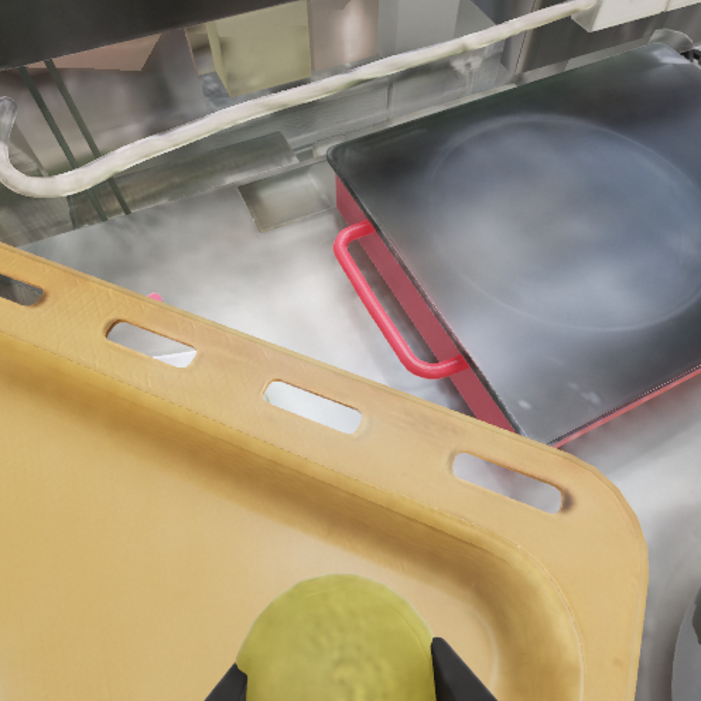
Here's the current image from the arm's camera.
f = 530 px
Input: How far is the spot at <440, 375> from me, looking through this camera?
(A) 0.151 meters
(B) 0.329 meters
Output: B
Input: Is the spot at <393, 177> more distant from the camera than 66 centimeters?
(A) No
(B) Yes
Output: A
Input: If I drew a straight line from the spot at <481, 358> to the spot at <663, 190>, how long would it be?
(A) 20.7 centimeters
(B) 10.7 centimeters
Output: A
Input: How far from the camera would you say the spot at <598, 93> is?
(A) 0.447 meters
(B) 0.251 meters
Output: A
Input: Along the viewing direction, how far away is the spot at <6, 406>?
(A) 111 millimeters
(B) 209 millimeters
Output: B
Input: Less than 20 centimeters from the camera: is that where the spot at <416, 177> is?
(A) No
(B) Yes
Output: A
